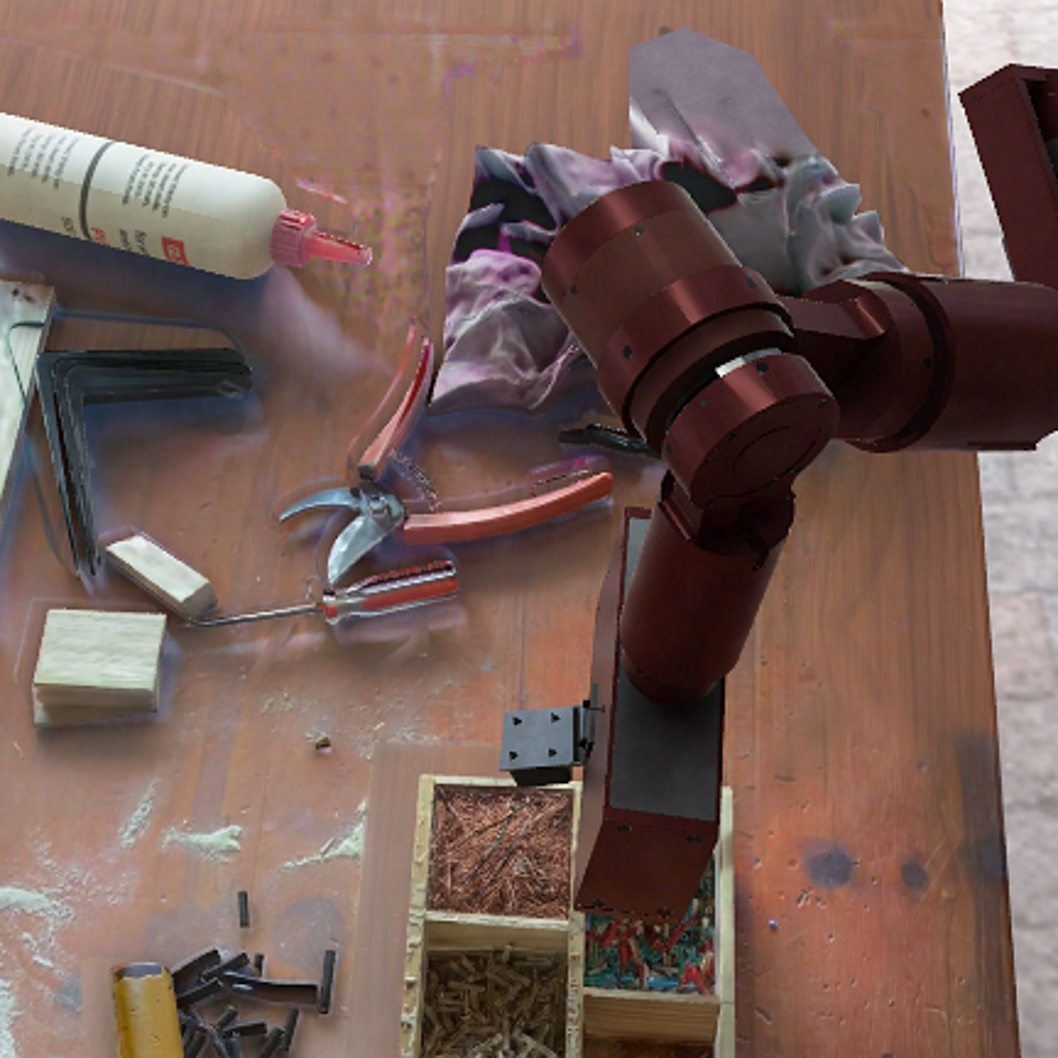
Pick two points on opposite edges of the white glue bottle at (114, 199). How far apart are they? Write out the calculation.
Actual span ~ 5.7 cm
Edge pixels: (103, 244), (128, 144)
Apparent span = sqrt((128 - 103)**2 + (244 - 144)**2) = 103 px
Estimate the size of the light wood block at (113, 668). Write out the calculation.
Actual span ~ 6.1 cm
Edge pixels: (37, 668), (161, 668)
Apparent span = 161 - 37 = 124 px
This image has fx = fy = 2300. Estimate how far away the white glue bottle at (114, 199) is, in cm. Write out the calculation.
Distance = focal length * actual span / apparent span = 2300 * 5.7 / 103 = 127.3 cm
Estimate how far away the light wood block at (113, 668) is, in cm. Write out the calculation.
Distance = focal length * actual span / apparent span = 2300 * 6.1 / 124 = 113.1 cm
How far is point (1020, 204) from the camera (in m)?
0.94
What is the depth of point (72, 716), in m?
1.13
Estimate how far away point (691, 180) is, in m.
1.24
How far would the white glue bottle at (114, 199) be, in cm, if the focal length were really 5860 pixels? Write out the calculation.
Distance = focal length * actual span / apparent span = 5860 * 5.7 / 103 = 324.3 cm
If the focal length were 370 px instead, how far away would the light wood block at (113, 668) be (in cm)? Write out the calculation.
Distance = focal length * actual span / apparent span = 370 * 6.1 / 124 = 18.2 cm
